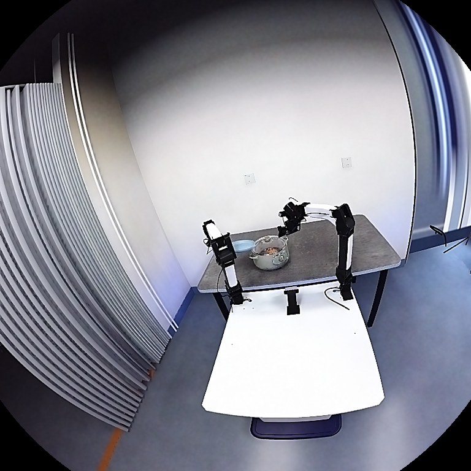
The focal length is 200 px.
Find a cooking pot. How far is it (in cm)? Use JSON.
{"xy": [261, 260], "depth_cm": 123.9}
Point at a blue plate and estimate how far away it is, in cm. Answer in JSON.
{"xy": [246, 246], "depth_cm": 128.6}
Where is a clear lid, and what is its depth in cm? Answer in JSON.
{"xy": [271, 246], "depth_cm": 123.1}
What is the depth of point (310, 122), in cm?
130.6
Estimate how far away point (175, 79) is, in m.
1.283
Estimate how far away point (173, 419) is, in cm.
102.2
